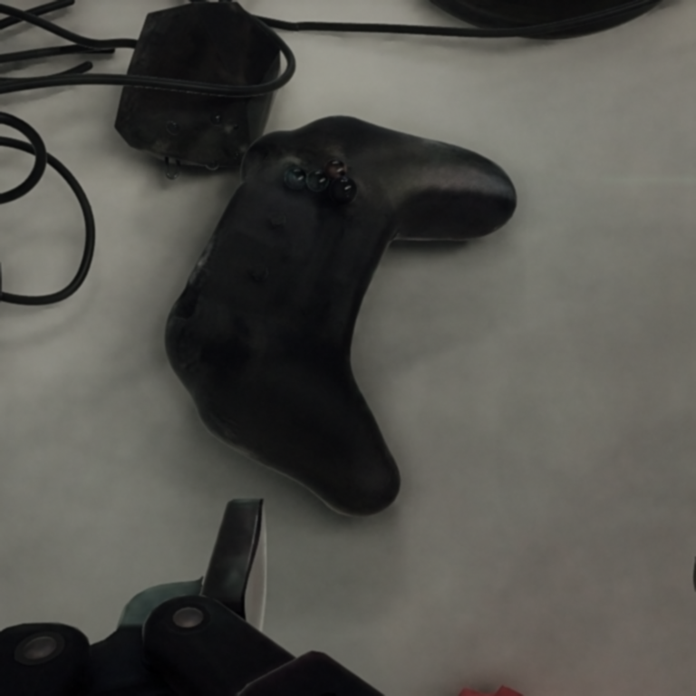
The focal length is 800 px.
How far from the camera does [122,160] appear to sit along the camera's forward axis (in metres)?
0.37

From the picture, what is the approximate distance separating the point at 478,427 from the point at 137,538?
0.464 ft

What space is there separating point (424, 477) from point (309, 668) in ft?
0.74

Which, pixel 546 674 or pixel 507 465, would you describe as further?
pixel 507 465

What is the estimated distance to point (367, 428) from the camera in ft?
0.93

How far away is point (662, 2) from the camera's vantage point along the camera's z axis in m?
0.38

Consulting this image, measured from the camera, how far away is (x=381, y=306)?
13.38 inches

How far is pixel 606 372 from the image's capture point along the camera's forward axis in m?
0.32

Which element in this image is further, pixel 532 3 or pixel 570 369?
pixel 532 3

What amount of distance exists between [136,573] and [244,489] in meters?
0.05

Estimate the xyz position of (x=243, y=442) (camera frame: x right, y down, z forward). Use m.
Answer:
(-0.037, 0.034, 0.287)

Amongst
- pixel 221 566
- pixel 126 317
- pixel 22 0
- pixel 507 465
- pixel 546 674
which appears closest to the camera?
pixel 221 566

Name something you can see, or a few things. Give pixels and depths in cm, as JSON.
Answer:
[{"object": "black game controller", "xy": [326, 225], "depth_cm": 30.7}]

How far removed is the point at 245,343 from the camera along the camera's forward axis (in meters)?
0.28

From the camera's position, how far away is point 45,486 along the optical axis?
0.32 metres

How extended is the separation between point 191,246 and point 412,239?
0.10 m

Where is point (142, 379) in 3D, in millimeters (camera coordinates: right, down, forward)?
(-86, 13, 336)

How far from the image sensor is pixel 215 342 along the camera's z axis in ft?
0.94
